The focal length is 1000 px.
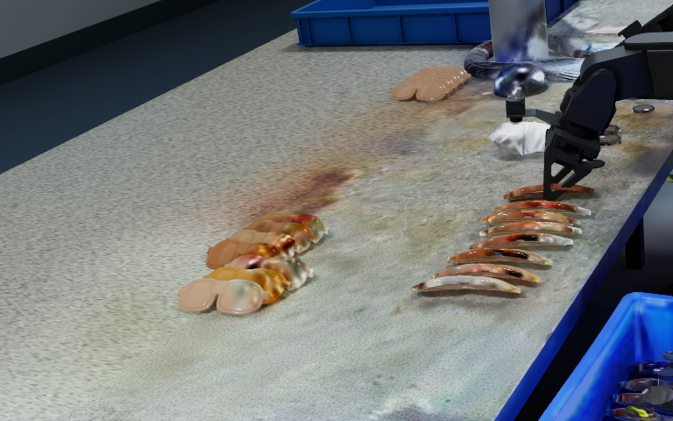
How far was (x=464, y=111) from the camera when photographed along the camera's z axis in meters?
1.82

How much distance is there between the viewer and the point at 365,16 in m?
2.37

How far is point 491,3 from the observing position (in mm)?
1999

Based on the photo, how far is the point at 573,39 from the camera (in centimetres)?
205.8

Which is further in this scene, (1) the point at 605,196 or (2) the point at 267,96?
(2) the point at 267,96

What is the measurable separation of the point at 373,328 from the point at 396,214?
324 mm

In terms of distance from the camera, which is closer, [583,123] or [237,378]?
[237,378]

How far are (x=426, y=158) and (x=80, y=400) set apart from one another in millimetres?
746

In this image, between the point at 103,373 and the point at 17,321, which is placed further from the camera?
the point at 17,321

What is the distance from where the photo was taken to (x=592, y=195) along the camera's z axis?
4.554 feet

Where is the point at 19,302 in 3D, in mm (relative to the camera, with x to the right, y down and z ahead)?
(-430, 124, 1351)

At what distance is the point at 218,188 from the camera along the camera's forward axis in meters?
1.65

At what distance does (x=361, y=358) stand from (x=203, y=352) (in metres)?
0.19

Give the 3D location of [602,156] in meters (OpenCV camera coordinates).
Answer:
(0.405, -0.082, 1.516)

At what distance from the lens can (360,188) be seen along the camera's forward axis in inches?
60.97

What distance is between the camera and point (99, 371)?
1.14 meters

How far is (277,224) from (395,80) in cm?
78.2
